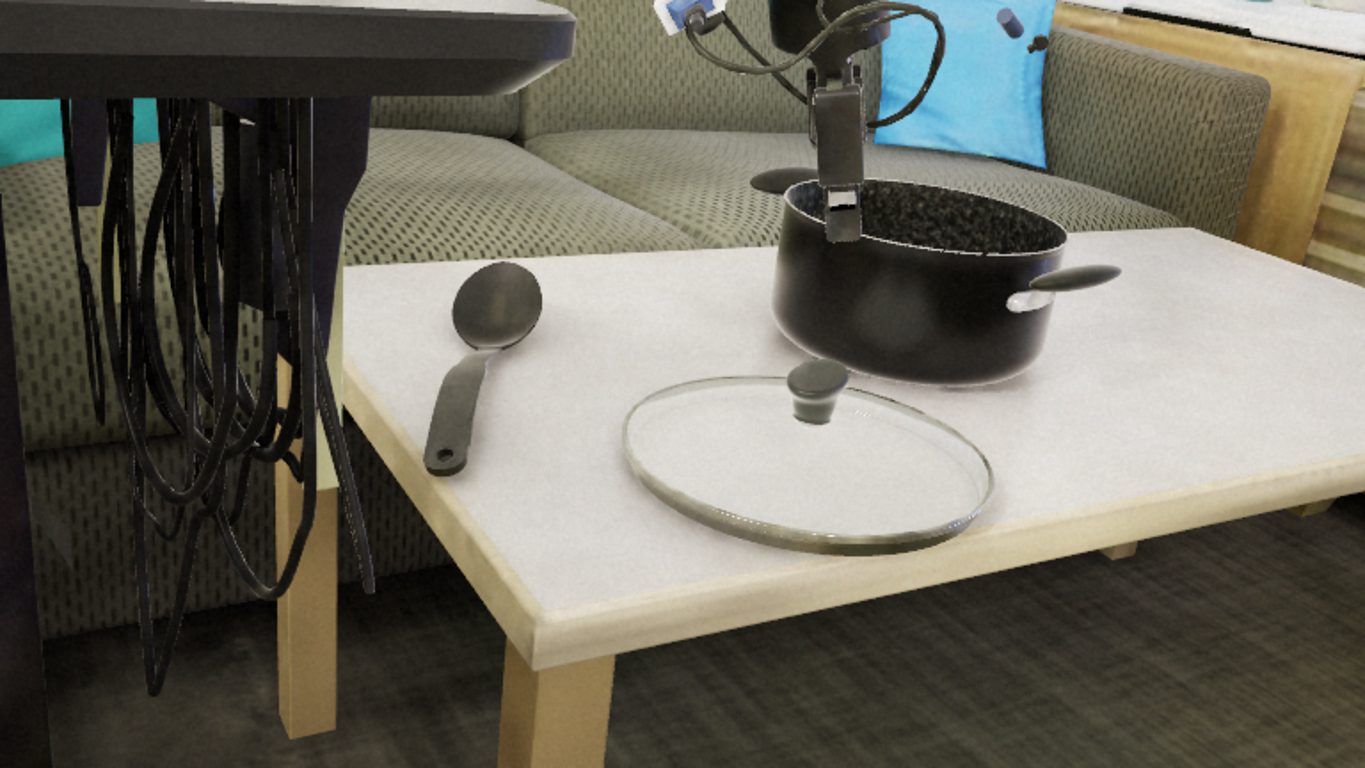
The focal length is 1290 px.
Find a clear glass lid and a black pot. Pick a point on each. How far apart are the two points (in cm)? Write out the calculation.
Clear glass lid: pixel (717, 452), depth: about 75.5 cm
Black pot: pixel (964, 297), depth: about 93.1 cm
Offset in the image plane: about 21.0 cm
Depth offset = 93.1 - 75.5 = 17.6 cm
Total distance = sqrt(offset in the image plane^2 + depth offset^2) = sqrt(21.0^2 + 17.6^2) = 27.4 cm
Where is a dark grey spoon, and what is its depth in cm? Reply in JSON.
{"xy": [480, 304], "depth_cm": 98.5}
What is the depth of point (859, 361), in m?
0.962
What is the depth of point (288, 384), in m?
1.058
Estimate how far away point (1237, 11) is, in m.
1.945
